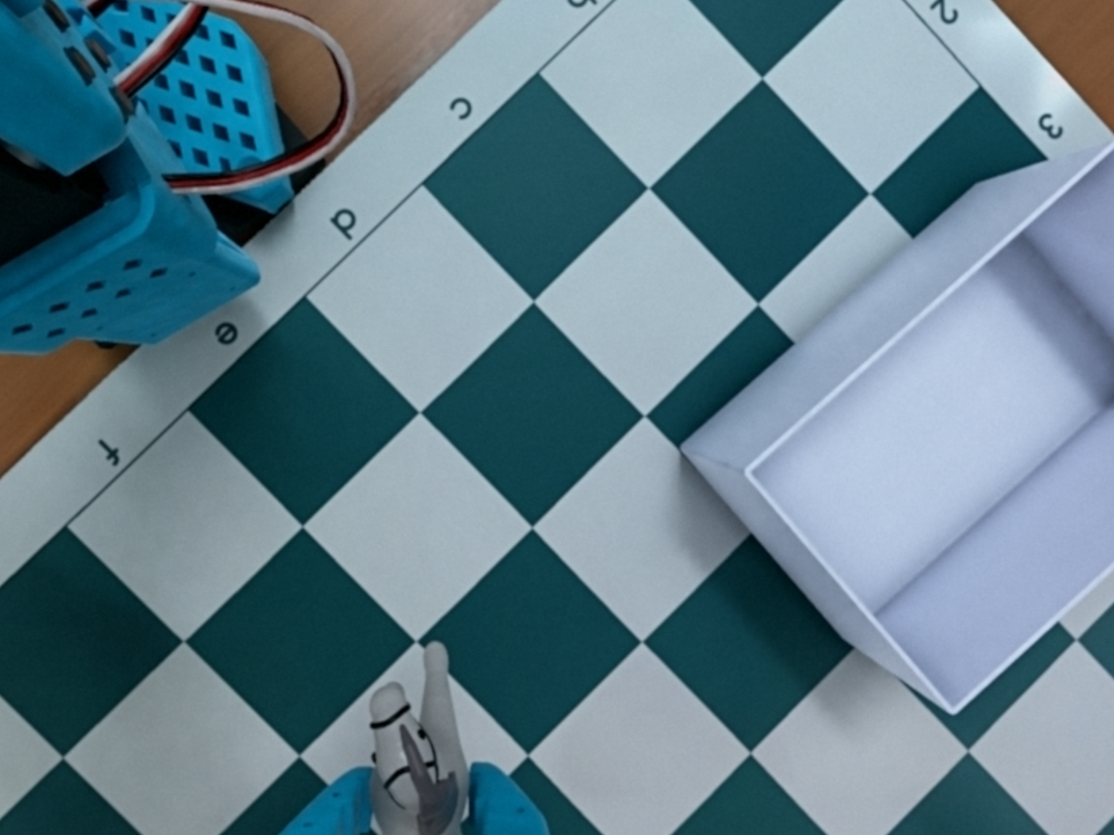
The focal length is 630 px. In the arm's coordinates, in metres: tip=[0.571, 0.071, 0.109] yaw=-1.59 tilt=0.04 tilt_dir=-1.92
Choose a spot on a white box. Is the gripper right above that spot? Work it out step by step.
White box: at (1021, 379)
Spot straight below the gripper: (444, 627)
Offset right in the image ≈ 0.208 m
Offset up in the image ≈ 0.088 m
Image right, in the arm's axes = (cos(yaw), sin(yaw)) = (cos(-1.59), sin(-1.59)) = (-0.019, -1.000)
Image up, in the arm's axes = (-sin(yaw), cos(yaw)) = (1.000, -0.019)
Move = offset right × image right + offset up × image up = 0.208 × (-0.019, -1.000) + 0.088 × (1.000, -0.019) = (0.084, -0.210) m
New position = tip + move = (0.571, 0.071) + (0.084, -0.210) = (0.655, -0.139) m
Length of the move = √(0.084² + (-0.210)²) = 0.226 m
Lined up (within 0.02 m)? 0.226 ≥ 0.02, so no
